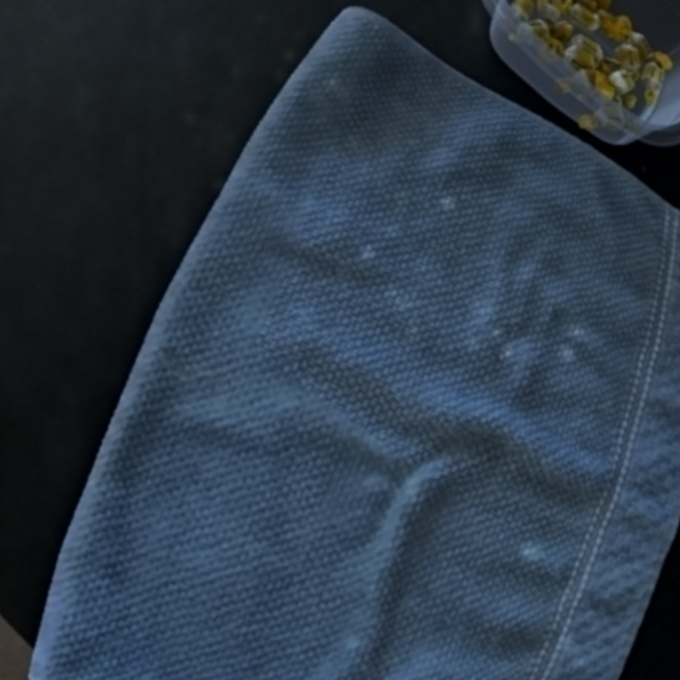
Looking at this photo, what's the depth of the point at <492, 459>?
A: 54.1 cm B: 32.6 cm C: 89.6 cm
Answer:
B: 32.6 cm
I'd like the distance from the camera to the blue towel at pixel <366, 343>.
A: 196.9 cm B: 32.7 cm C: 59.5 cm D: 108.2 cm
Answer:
B: 32.7 cm
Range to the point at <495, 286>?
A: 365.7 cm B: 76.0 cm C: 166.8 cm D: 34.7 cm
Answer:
D: 34.7 cm
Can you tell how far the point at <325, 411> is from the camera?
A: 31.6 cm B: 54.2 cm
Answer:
A: 31.6 cm
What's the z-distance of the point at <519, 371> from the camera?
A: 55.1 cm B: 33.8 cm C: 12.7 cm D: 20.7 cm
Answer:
B: 33.8 cm
